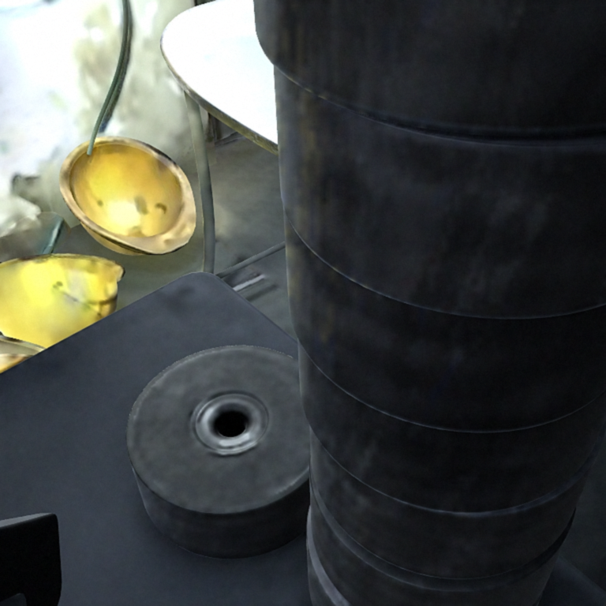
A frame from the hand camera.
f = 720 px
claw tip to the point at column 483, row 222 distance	61 mm
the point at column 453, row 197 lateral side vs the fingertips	right
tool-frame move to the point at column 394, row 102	6 mm right, 73 mm up and 15 mm forward
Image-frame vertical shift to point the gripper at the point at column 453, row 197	up
